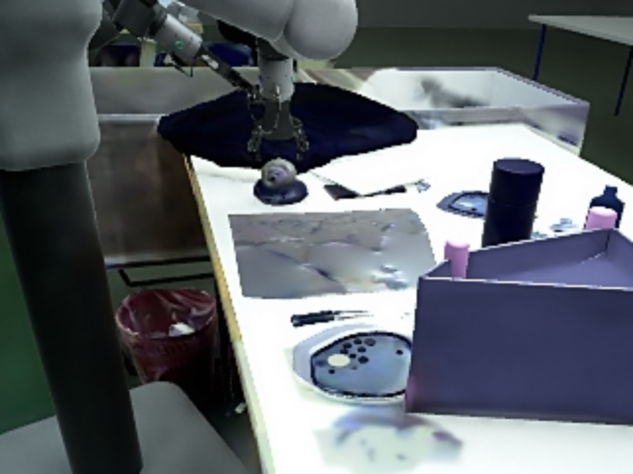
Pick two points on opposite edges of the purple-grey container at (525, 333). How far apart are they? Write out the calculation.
Physical span ~ 21.3 cm
Opposite edges: (546, 420), (557, 236)
Span in pixels = sqrt((557 - 546)**2 + (420 - 236)**2) = 184 px
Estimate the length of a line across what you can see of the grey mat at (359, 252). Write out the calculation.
Physical span ~ 33.3 cm
Opposite edges: (235, 258), (432, 250)
Span in pixels = sqrt((432 - 235)**2 + (258 - 250)**2) = 197 px
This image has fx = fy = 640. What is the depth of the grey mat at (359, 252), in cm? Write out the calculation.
Depth = focal length * physical span / span in pixels = 640 * 33.3 / 197 = 108.2 cm
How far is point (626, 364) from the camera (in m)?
0.68
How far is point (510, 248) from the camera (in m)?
0.71
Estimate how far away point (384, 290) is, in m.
0.97
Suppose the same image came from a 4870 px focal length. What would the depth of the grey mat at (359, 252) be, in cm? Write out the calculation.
Depth = focal length * physical span / span in pixels = 4870 * 33.3 / 197 = 823.2 cm
